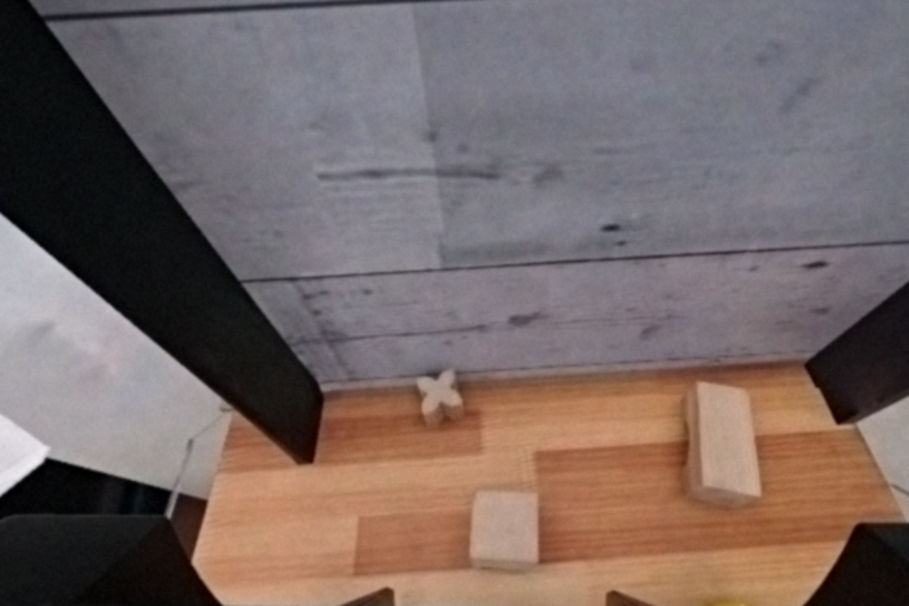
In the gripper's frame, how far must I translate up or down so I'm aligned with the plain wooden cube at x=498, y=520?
Down: 0.018 m.

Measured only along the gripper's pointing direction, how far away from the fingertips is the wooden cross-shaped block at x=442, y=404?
0.132 m.

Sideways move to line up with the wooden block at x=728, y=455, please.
Right: 0.125 m.

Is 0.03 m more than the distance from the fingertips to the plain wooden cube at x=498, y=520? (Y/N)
N.

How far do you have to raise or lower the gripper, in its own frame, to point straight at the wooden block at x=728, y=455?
Down: 0.015 m.

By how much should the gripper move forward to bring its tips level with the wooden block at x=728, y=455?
0.100 m.

